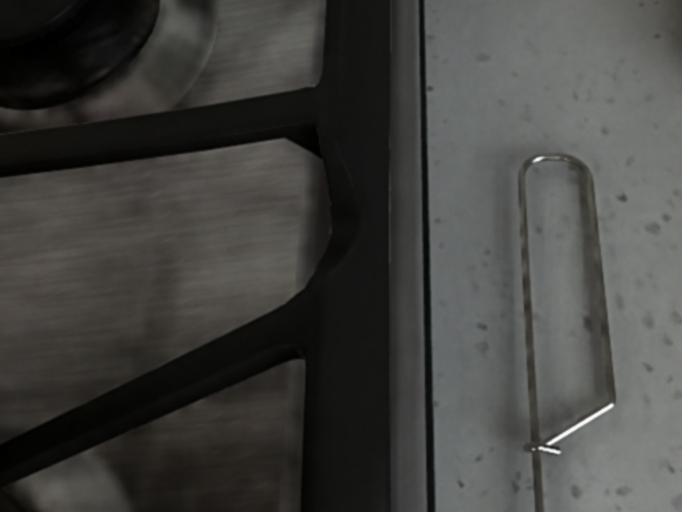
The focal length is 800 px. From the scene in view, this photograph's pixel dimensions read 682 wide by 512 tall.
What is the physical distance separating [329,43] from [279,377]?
10.8cm

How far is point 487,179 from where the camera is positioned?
0.785 ft

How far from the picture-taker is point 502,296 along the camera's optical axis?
0.22 metres

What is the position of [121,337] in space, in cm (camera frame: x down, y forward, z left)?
(2.8, 28.9, 7.4)

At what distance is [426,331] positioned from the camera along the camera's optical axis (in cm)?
22.1

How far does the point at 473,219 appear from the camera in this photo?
0.23 metres

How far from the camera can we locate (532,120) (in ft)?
0.80

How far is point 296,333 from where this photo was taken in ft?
0.59

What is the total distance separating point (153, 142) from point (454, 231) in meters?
0.09

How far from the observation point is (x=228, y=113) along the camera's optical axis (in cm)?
21.8

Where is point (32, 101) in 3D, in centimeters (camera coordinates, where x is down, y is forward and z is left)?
(-6.1, 33.1, 12.0)

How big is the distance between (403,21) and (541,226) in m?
0.09

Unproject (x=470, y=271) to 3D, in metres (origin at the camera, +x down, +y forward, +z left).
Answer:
(0.004, 0.227, -0.038)

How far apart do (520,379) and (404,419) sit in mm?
33

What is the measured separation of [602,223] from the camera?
0.726 feet

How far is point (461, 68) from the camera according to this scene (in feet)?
0.86
